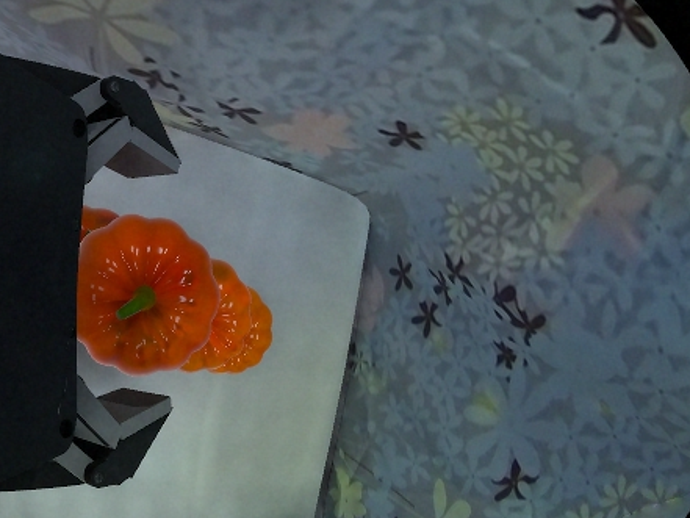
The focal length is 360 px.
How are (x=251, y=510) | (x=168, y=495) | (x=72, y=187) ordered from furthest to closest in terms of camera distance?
(x=251, y=510)
(x=168, y=495)
(x=72, y=187)

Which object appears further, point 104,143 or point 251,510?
point 251,510

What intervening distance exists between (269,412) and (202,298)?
0.244 m

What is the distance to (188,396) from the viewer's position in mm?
312

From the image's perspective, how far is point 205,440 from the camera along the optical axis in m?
0.316

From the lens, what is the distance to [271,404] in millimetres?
360

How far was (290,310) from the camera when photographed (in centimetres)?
38.3

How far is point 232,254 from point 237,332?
0.141 m

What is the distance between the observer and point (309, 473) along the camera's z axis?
1.236 feet

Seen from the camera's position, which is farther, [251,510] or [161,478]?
[251,510]

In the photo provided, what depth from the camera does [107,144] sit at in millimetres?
90

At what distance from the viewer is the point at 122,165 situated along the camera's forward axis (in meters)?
0.123

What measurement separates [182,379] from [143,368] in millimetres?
189

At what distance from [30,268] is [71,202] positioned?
19mm

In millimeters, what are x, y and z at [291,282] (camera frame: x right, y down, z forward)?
(-57, 25, 387)

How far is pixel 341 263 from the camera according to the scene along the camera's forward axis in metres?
0.425

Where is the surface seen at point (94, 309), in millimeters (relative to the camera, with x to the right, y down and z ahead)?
(-111, 22, 132)
